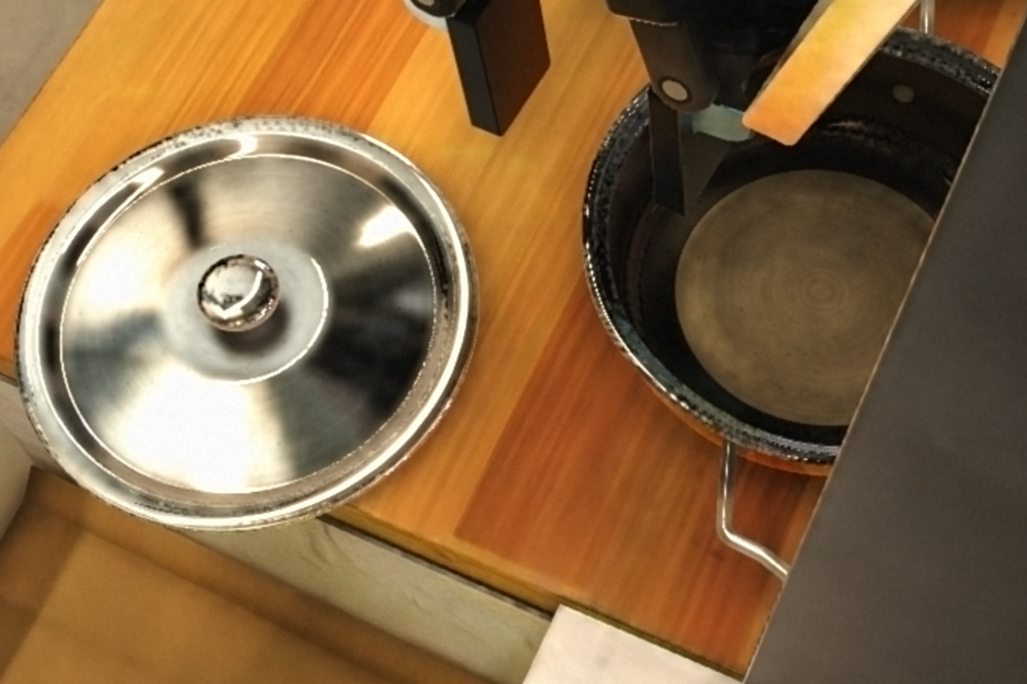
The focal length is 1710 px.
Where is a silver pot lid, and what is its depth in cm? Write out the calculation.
Position in the image: (251, 398)
Opposite edges: (22, 399), (471, 249)
Apparent span = √((471 - 22)² + (399 - 249)²) = 473 px
Actual span ≈ 9.9 cm
Depth = focal length × actual span / apparent span = 1710 × 9.9 / 473 = 35.8 cm
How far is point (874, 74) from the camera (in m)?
0.361
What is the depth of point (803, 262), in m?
0.360
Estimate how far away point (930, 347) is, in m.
0.186
